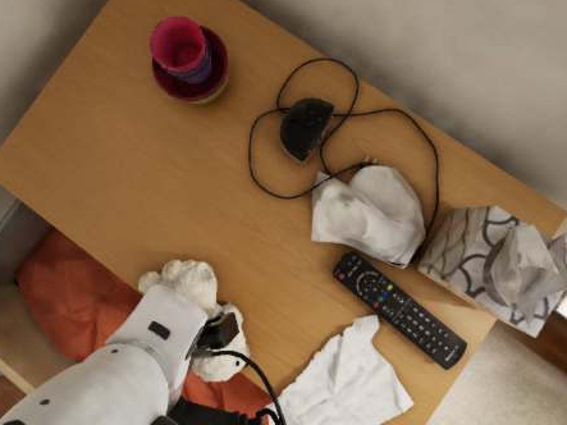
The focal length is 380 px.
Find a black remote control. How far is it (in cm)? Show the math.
Position in the image: (360, 272)
Edge pixels: (340, 259), (459, 359)
Size in the image = sqrt((459 - 340)**2 + (359 - 259)**2) = 155 px
Physical size ~ 21.6 cm
Distance = focal length * physical size / size in the image = 380 * 21.6 / 155 = 53.0 cm
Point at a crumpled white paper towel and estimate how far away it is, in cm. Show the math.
Position in the image: (388, 228)
Edge pixels: (312, 191), (423, 226)
Size in the image = sqrt((423 - 312)**2 + (226 - 191)**2) = 116 px
Physical size ~ 17.2 cm
Distance = focal length * physical size / size in the image = 380 * 17.2 / 116 = 56.3 cm
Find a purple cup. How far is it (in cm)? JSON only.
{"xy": [197, 76], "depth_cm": 57.1}
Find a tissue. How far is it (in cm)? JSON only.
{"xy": [516, 251], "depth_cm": 42.0}
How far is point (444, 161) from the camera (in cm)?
59.4
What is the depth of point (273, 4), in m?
0.68
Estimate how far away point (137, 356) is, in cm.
32.9
